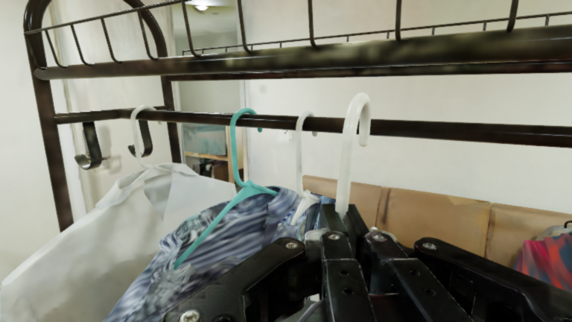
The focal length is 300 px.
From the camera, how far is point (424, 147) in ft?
6.133

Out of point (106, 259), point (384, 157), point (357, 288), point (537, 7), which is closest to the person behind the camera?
point (357, 288)

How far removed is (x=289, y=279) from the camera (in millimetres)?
117

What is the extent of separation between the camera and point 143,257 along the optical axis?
0.486 m

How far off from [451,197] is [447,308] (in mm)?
1910

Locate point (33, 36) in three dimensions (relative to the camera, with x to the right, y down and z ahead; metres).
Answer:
(-0.333, -0.165, 0.390)

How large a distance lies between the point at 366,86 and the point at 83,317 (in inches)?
74.90

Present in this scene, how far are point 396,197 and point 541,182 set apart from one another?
751 mm

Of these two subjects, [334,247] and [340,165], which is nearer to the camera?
[334,247]

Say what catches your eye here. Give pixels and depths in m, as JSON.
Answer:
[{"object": "clothes rack", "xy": [398, 61], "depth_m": 0.179}, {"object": "teal clothes hanger", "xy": [248, 191], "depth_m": 0.400}]

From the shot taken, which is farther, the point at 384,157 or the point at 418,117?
the point at 384,157

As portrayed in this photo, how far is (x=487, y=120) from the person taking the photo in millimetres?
1676

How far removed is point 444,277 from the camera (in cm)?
12.1

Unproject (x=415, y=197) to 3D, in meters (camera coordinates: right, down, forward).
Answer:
(0.796, 0.223, 1.818)

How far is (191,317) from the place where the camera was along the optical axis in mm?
79

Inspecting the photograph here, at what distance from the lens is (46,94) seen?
0.409 metres

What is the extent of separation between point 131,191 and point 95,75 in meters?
0.190

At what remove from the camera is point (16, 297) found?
348 millimetres
